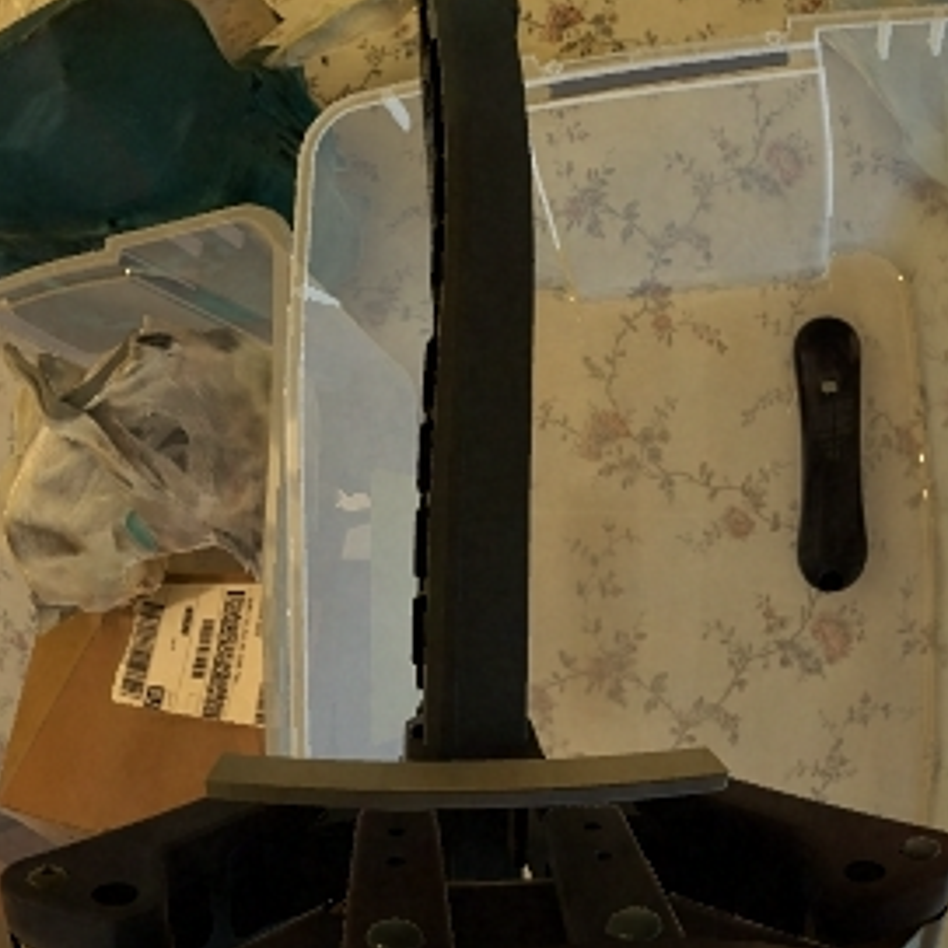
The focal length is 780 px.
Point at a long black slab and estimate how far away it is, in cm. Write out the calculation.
Location: (460, 1)
Opposite edges: (433, 332), (534, 333)
Size in the image = sqrt((534 - 433)^2 + (333 - 332)^2) = 101 px
Physical size ≈ 2.2 cm
Depth = focal length * physical size / size in the image = 780 * 2.2 / 101 = 17.0 cm
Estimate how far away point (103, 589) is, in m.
0.49
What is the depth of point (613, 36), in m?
0.61
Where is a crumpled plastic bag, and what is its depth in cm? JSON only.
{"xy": [194, 477], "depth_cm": 46.6}
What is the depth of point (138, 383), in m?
0.44
